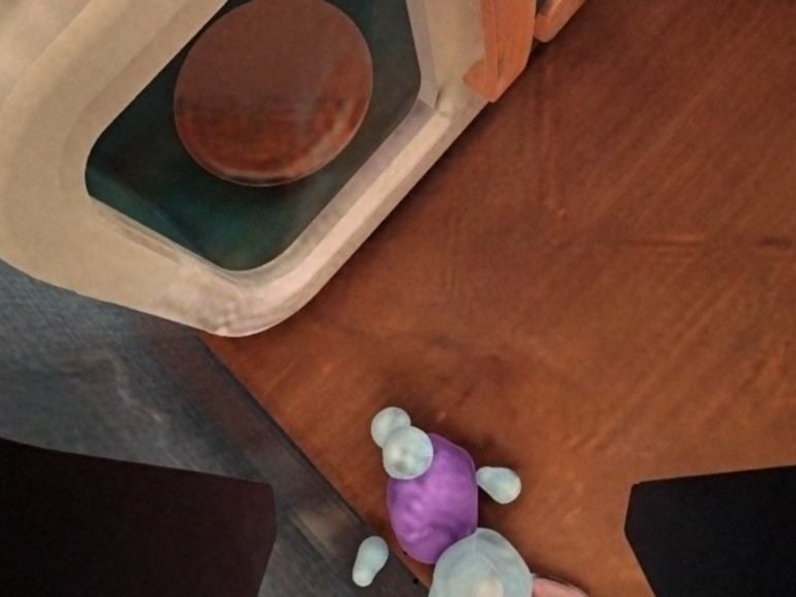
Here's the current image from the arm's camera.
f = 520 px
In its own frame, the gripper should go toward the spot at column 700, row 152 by 4.2 inches right and 2.1 inches up.
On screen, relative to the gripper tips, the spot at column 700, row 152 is higher.
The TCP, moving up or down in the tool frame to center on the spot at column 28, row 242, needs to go 1.9 inches up.
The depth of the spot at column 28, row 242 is 3.7 inches.
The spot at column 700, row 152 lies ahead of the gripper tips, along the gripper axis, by 5.4 inches.
